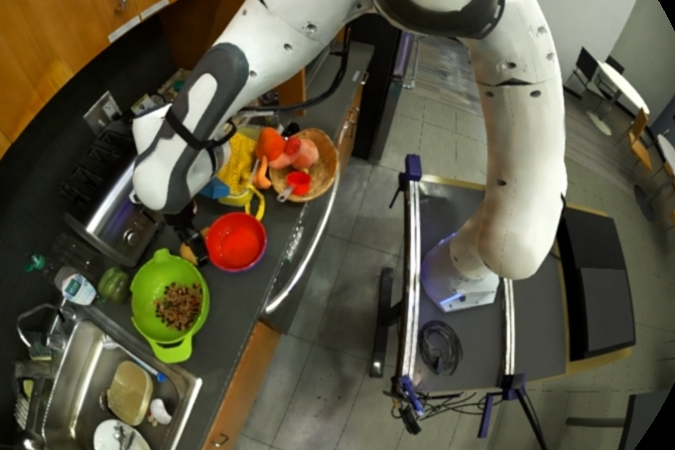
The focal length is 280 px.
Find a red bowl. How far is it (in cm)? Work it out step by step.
Position in the image: (242, 239)
Opposite edges: (235, 212), (235, 271)
Size in pixels = 271 - 212 = 59 px
Physical size ≈ 13.6 cm
Distance = focal length × physical size / size in pixels = 280 × 13.6 / 59 = 64.5 cm
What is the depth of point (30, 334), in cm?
46.0
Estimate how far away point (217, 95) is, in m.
0.257
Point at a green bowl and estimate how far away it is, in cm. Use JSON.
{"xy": [170, 266], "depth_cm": 58.0}
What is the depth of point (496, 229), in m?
0.279
